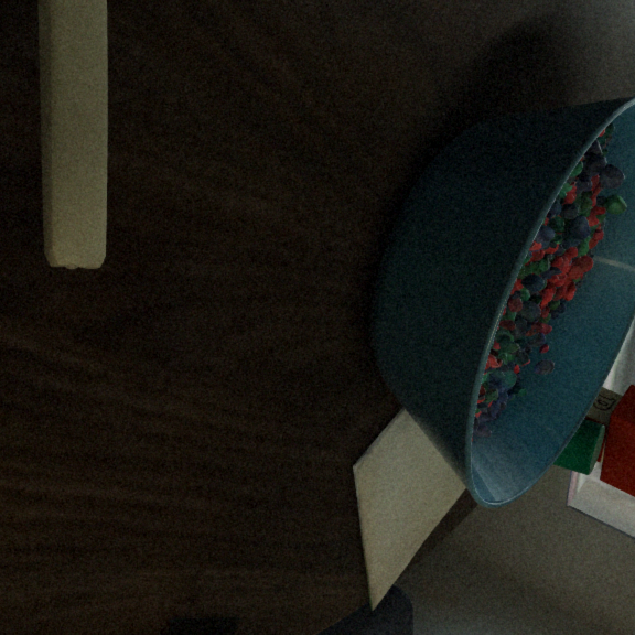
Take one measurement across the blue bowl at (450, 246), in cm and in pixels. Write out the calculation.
True size ≈ 13.6 cm
Edges: (437, 449), (585, 103)
Size in pixels = sqrt((585 - 437)^2 + (449 - 103)^2) = 376 px
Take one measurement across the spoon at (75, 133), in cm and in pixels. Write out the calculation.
True size ≈ 1.1 cm
Edges: (40, 135), (107, 133)
Size in pixels = sqrt((107 - 40)^2 + (135 - 133)^2) = 67 px
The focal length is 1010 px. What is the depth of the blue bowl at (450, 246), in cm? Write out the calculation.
Depth = focal length * true size / size in pixels = 1010 * 13.6 / 376 = 36.5 cm
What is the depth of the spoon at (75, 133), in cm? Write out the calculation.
Depth = focal length * true size / size in pixels = 1010 * 1.1 / 67 = 16.6 cm
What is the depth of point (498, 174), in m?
0.351
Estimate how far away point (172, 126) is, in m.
0.263
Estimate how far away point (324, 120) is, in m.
0.321
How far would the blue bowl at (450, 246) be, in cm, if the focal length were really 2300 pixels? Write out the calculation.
Depth = focal length * true size / size in pixels = 2300 * 13.6 / 376 = 83.2 cm
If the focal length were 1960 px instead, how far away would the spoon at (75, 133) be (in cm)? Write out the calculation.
Depth = focal length * true size / size in pixels = 1960 * 1.1 / 67 = 32.2 cm
